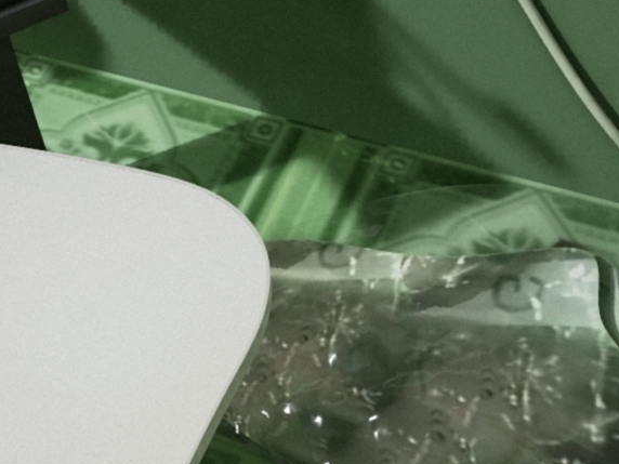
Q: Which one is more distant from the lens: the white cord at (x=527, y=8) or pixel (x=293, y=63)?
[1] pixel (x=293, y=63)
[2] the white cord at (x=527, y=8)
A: [1] pixel (x=293, y=63)
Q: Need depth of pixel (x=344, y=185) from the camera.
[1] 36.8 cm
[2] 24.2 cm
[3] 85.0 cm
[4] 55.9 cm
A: [3] 85.0 cm
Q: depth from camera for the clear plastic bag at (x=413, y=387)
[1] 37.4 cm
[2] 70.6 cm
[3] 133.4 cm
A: [2] 70.6 cm
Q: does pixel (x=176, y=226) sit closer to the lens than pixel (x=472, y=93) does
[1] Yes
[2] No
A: [1] Yes
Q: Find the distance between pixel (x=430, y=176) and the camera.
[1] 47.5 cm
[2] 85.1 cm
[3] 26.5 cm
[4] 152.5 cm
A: [2] 85.1 cm
